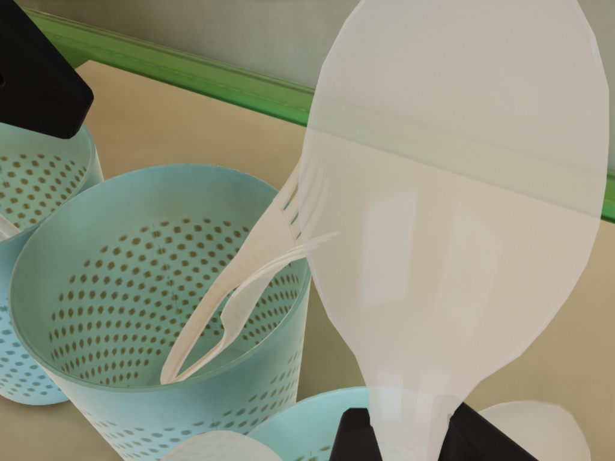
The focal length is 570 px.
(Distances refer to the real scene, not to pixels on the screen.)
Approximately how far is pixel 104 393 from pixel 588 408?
0.216 metres

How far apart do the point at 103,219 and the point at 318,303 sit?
13.0cm

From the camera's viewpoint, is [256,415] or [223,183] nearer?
[256,415]

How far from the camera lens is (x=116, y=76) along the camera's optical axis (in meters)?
0.466

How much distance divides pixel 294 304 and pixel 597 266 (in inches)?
8.88

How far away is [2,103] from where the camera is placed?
115mm

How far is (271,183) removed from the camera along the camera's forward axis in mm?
371

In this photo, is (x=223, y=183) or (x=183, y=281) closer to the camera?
(x=223, y=183)

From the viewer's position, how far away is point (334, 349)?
28.4cm

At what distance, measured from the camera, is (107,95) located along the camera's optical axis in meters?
0.447

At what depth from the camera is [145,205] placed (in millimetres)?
219

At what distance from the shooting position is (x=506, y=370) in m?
0.275

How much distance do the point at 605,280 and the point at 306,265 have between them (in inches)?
8.37

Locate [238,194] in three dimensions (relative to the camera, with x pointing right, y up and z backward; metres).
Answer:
(-0.026, 0.013, -0.214)

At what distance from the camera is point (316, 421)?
152mm

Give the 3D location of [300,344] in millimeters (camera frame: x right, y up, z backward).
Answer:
(-2, -38, -192)

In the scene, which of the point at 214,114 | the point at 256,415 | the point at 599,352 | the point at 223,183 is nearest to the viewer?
the point at 256,415

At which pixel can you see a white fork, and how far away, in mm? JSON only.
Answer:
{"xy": [248, 298], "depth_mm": 191}
